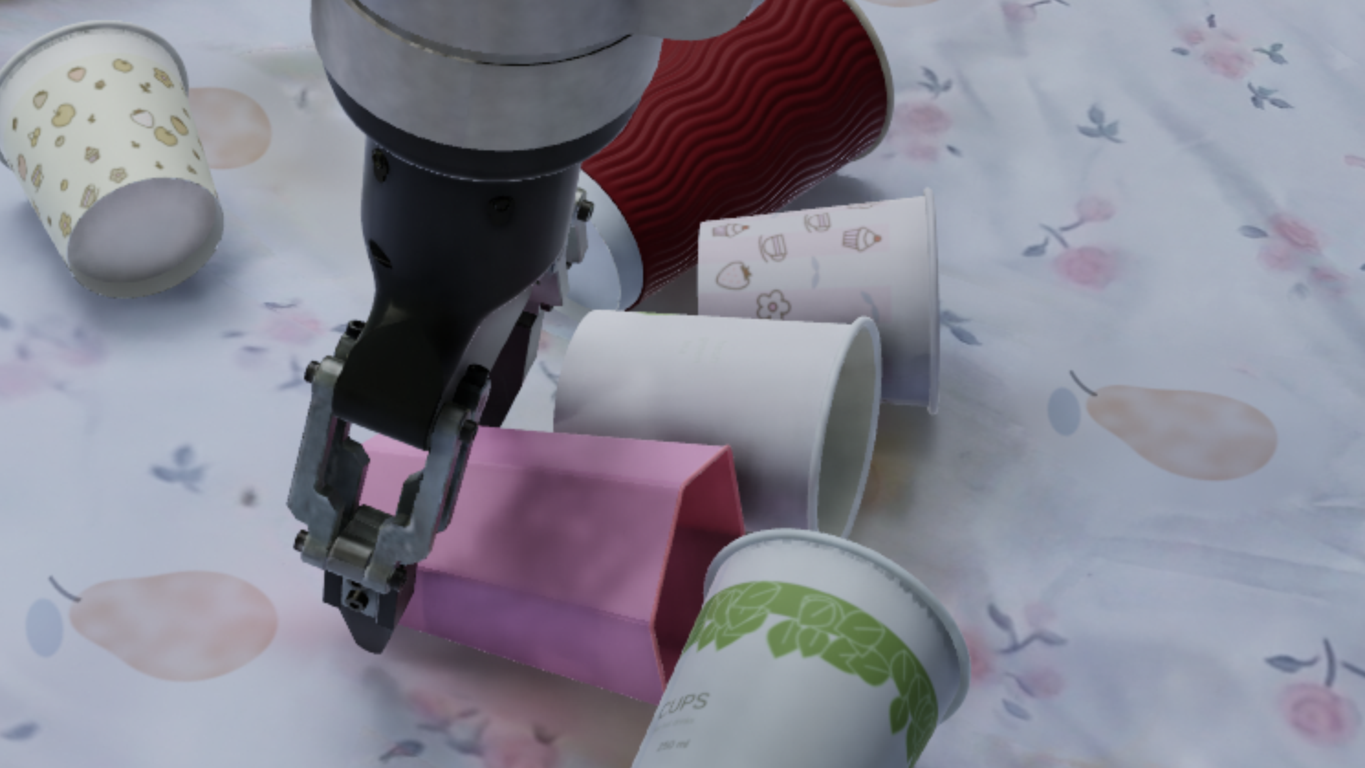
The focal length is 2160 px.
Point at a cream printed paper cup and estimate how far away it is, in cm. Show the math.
Position in the image: (83, 110)
Edge pixels: (65, 25), (136, 296)
Span in pixels = sqrt((136 - 65)**2 + (296 - 25)**2) = 280 px
Real span ~ 9.2 cm
Distance = focal length * real span / span in pixels = 2160 * 9.2 / 280 = 71.0 cm
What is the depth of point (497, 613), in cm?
56.8
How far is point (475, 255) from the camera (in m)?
0.478
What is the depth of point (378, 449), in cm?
58.6
